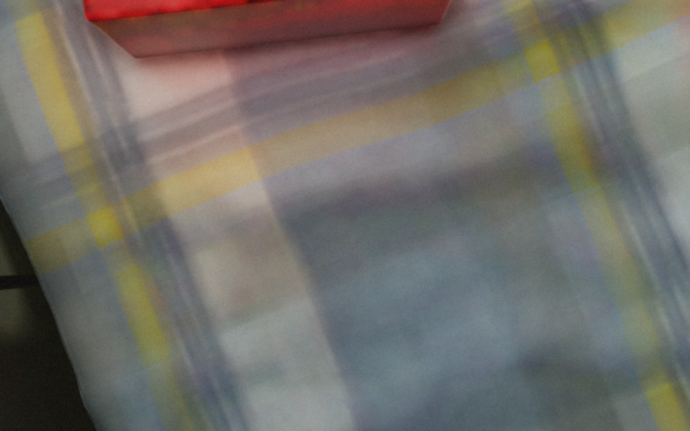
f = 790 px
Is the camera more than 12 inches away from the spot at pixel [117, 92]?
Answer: No
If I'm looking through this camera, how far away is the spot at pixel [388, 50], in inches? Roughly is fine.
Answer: The distance from the camera to the spot at pixel [388, 50] is 6 inches.
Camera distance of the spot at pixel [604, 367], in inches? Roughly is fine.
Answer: Looking through the camera, the spot at pixel [604, 367] is about 6 inches away.
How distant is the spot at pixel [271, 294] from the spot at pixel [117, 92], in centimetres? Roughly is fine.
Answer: Between the spot at pixel [117, 92] and the spot at pixel [271, 294], the distance is 5 centimetres.
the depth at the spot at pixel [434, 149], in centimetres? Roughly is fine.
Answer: The distance between the lens and the spot at pixel [434, 149] is 15 centimetres.
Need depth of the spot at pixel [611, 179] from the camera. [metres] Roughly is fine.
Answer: The spot at pixel [611, 179] lies at roughly 0.15 metres from the camera.
